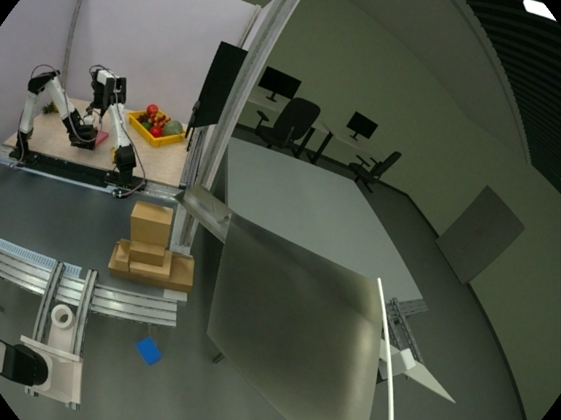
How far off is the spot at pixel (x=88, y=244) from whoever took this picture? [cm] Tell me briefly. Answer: Somewhere near 57.2 cm.
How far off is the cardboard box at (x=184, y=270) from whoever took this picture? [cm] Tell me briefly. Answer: Somewhere near 65.2 cm.
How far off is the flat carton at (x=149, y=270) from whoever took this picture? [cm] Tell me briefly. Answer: Somewhere near 56.5 cm.
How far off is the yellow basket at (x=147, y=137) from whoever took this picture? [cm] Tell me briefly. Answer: Somewhere near 109.7 cm.
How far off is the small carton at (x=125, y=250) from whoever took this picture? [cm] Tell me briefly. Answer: Somewhere near 53.6 cm.
